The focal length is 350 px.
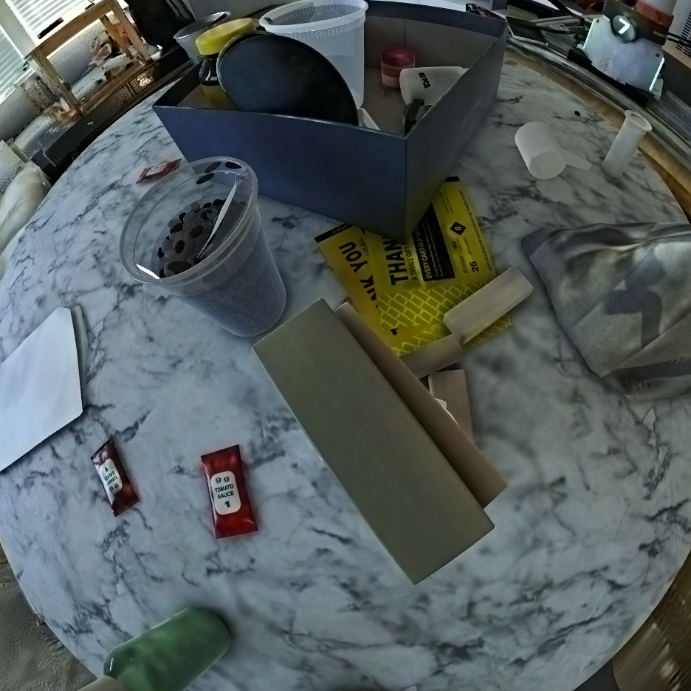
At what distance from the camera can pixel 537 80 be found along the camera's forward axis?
0.38 metres

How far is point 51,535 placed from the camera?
23.5cm

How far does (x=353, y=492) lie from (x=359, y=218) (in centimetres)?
25.1

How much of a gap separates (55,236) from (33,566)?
45.7 cm

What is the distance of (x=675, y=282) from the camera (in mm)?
146

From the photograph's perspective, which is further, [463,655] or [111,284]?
[111,284]

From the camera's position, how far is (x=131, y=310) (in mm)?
307

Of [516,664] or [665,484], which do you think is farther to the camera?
[665,484]

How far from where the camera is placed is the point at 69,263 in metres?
0.35

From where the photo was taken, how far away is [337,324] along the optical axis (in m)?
0.09

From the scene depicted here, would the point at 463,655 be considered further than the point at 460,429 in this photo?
Yes

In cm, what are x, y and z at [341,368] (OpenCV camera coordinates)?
(-0.1, 0.6, 8.8)

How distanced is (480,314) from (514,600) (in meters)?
0.21

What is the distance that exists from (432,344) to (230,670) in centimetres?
30.8

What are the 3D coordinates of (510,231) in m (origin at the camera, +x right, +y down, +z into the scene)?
(0.151, -0.105, 0.283)

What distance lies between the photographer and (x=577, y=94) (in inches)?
15.82

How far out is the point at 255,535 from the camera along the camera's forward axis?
22.4 centimetres
